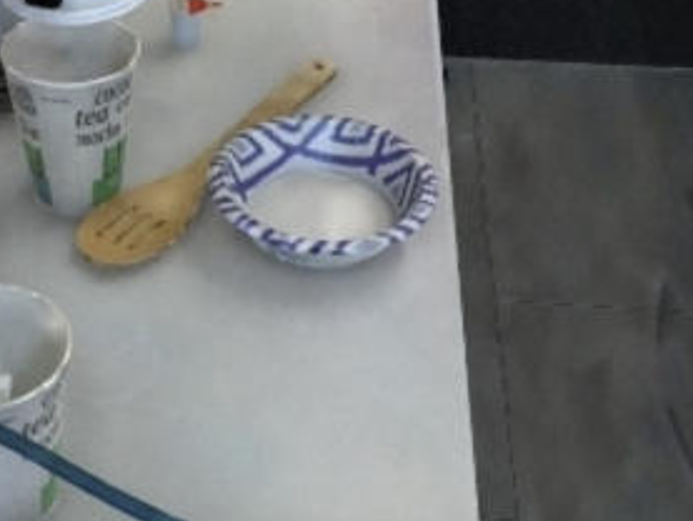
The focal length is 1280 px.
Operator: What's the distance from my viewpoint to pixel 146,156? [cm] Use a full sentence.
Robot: Along the camera's viewing axis, pixel 146,156 is 91.6 cm out.
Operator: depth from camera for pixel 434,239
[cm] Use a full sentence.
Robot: Looking through the camera, pixel 434,239 is about 86.9 cm away.
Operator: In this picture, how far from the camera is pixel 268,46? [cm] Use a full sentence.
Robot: The distance from the camera to pixel 268,46 is 104.2 cm.
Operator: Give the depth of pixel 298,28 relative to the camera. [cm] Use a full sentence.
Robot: The range from the camera to pixel 298,28 is 106.6 cm.
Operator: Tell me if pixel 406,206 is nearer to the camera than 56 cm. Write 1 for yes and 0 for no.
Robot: 0
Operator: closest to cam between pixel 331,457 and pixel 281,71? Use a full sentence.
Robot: When pixel 331,457 and pixel 281,71 are compared by distance to the camera, the closer is pixel 331,457.
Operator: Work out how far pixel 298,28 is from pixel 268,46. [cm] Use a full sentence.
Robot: The distance separating pixel 298,28 and pixel 268,46 is roughly 3.8 cm.
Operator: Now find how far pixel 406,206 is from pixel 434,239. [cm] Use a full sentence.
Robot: The estimated distance from pixel 406,206 to pixel 434,239 is 2.9 cm.
